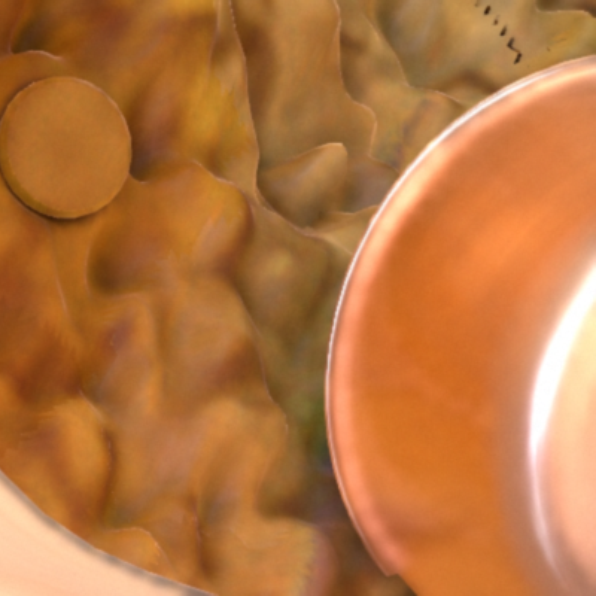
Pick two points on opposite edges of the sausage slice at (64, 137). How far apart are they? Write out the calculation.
Physical size ≈ 2.8 cm
Opposite edges: (64, 77), (64, 217)
Apparent size = 217 - 77 = 140 px
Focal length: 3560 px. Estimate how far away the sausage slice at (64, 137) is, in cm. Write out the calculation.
Distance from the camera = focal length · physical size / apparent size = 3560 · 2.8 / 140 = 71.2 cm
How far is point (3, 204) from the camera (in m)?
0.69
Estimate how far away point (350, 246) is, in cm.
73.3
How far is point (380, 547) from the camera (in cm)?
69.4
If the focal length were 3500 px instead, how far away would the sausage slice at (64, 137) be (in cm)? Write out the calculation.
Distance from the camera = focal length · physical size / apparent size = 3500 · 2.8 / 140 = 70.0 cm
